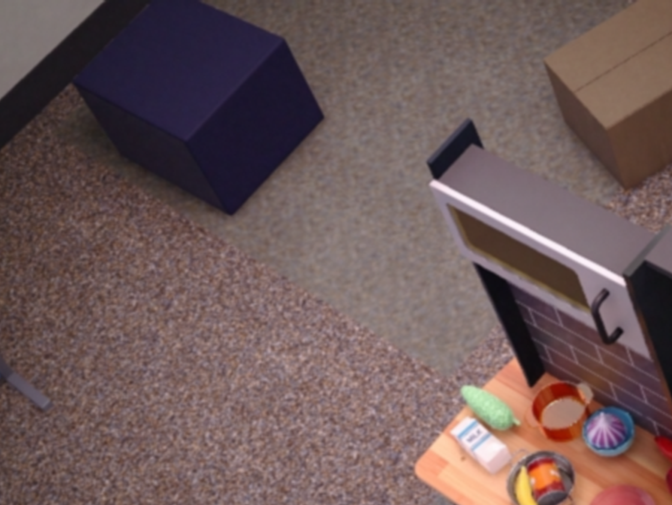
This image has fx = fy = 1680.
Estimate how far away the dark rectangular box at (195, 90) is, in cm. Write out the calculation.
Actual span ≈ 46.9 cm
Edge pixels: (127, 26), (277, 167)
Span in the image = √((277 - 127)² + (167 - 26)²) = 206 px
Distance = focal length × actual span / span in the image = 1680 × 46.9 / 206 = 382.5 cm
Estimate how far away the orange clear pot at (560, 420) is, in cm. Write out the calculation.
Actual span ≈ 8.7 cm
Edge pixels: (546, 437), (573, 384)
Span in the image = √((573 - 546)² + (437 - 384)²) = 59 px
Distance = focal length × actual span / span in the image = 1680 × 8.7 / 59 = 247.7 cm
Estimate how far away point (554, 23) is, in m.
3.691
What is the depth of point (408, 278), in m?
3.396
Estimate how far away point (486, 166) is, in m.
2.104
